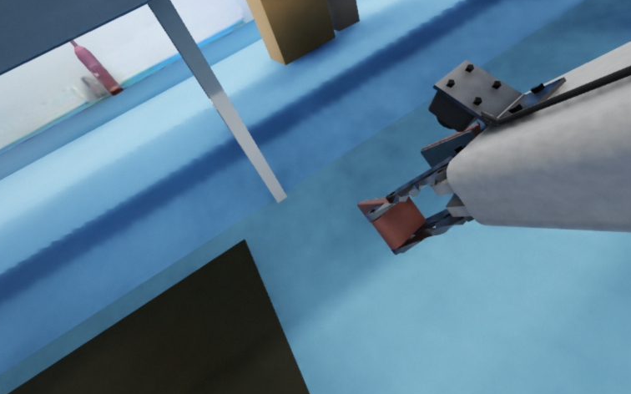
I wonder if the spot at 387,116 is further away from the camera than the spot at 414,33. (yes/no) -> no
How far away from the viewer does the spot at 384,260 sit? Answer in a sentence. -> The depth is 64.2 cm.
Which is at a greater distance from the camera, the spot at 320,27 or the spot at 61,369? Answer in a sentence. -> That would be the spot at 320,27.
